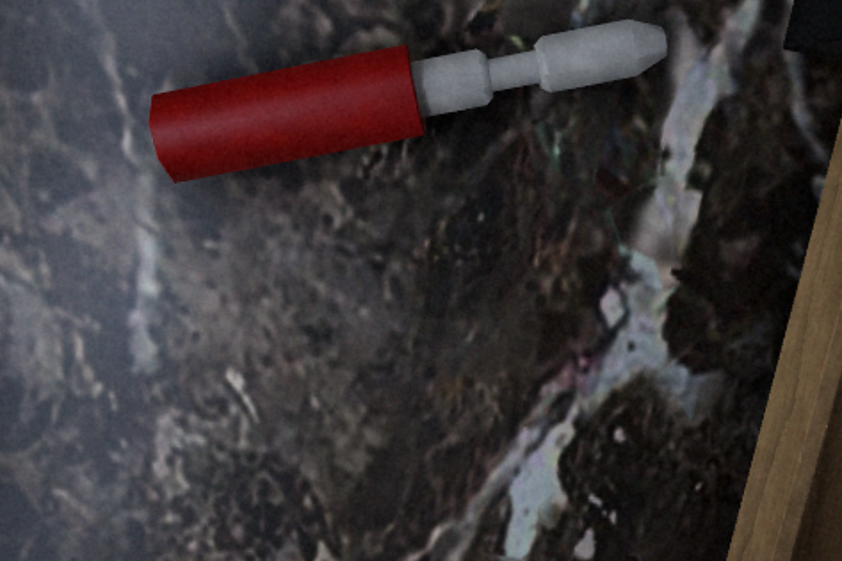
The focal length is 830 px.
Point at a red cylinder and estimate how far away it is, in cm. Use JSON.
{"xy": [319, 116], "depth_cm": 11.6}
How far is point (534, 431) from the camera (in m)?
0.138
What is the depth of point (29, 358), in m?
0.138
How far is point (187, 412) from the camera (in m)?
0.139
